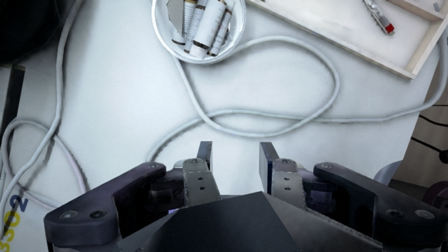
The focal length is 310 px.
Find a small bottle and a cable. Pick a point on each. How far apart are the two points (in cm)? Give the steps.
Small bottle: at (207, 31), depth ≈ 39.5 cm
Cable: at (442, 45), depth ≈ 45.7 cm
Difference across the image ≈ 34.1 cm
Depth difference = 45.7 − 39.5 = 6.2 cm
Straight-line distance = √(difference across the image² + depth difference²) = √(34.1² + 6.2²) = 34.7 cm
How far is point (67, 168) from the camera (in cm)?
48.8
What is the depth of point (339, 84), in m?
0.455
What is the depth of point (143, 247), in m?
0.067
